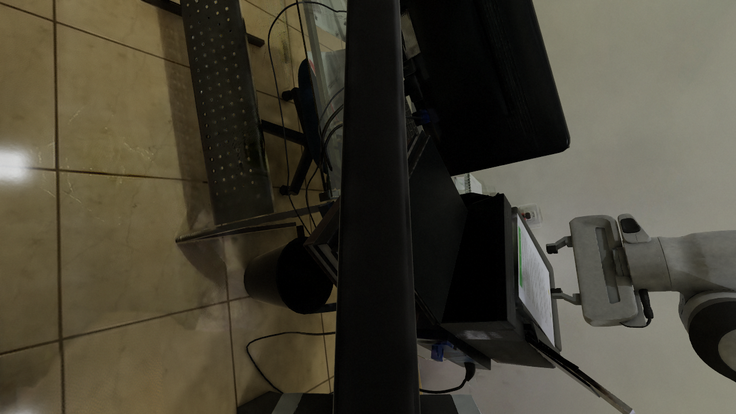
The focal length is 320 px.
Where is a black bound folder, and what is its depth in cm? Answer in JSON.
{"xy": [377, 96], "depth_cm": 8.2}
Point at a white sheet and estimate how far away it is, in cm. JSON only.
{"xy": [531, 264], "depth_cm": 78.4}
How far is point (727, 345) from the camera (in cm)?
39.8
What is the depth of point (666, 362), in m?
1.328
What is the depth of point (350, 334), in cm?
6.2
